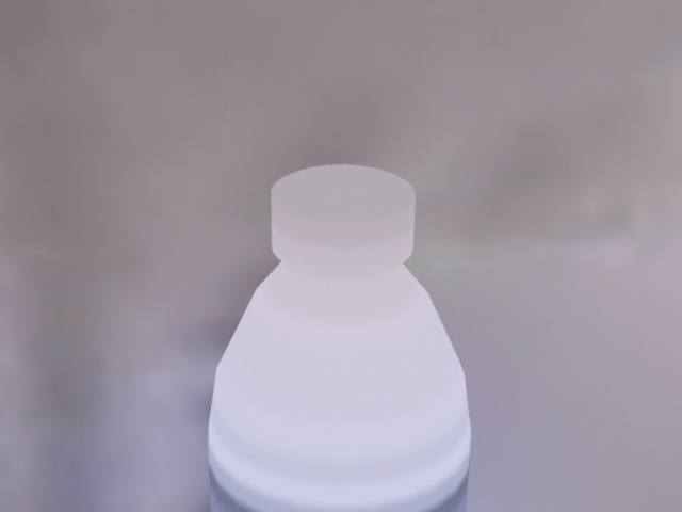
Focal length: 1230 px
At what distance from the camera does the spot at pixel [371, 270] appear?
Answer: 26.4 cm
How far is the spot at pixel [215, 450] from me, looking through this camera?
Answer: 28.6 cm
What distance separates the spot at pixel [371, 438] from the camera?
Answer: 26.6 cm
Tell me the distance between the camera and the spot at pixel [272, 344].
Answer: 27.0 cm
From this vantage point, how far off is the spot at pixel [222, 479]?
Answer: 28.5 cm
